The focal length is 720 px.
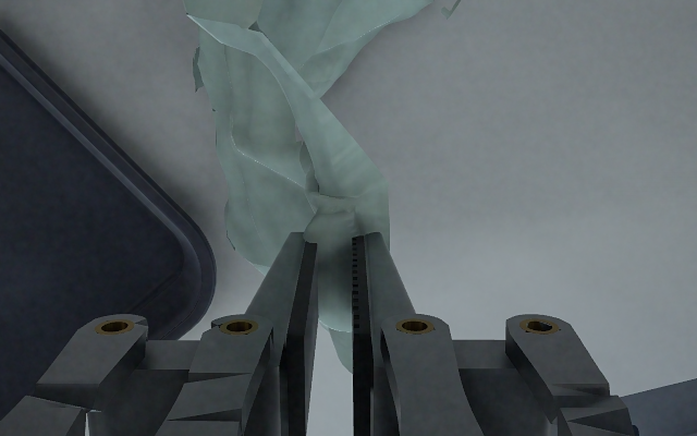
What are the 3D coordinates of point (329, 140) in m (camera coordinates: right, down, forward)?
(-0.005, -0.018, 0.170)

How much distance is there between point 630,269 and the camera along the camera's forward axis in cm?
39.9

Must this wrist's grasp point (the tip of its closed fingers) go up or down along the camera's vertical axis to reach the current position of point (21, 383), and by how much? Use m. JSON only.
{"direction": "down", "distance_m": 0.090}

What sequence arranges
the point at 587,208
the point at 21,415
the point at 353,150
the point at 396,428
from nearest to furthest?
the point at 21,415, the point at 396,428, the point at 353,150, the point at 587,208

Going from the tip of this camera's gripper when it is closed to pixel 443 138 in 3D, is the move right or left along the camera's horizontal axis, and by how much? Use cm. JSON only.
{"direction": "right", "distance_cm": 5.4}

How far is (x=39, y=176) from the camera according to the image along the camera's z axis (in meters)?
0.399

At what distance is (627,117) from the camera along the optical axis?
14.43 inches

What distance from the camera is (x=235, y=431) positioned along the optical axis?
0.270ft

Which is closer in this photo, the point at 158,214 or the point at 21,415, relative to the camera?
the point at 21,415

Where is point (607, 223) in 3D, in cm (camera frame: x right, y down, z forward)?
(14.1, 0.3, 39.0)

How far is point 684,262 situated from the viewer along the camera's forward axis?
39.5cm

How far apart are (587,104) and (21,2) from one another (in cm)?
29.4

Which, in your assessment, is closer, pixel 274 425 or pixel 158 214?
pixel 274 425

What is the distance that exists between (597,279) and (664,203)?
5.5cm

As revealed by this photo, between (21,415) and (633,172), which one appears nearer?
(21,415)

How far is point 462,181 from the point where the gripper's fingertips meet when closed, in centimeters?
21.6

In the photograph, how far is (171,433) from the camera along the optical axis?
3.22 inches

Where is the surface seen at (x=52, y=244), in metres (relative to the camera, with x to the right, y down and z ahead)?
(-0.171, 0.015, 0.415)

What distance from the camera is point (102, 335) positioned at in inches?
4.27

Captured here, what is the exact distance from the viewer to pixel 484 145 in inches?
14.86

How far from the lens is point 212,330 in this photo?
4.33 inches

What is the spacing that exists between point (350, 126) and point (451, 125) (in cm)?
5.3

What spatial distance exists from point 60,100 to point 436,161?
0.194 m

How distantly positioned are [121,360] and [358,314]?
45mm

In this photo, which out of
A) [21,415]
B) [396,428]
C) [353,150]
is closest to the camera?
[21,415]

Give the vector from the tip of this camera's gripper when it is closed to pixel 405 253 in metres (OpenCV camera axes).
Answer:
(0.036, 0.005, 0.222)

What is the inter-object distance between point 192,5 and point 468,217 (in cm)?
26.0
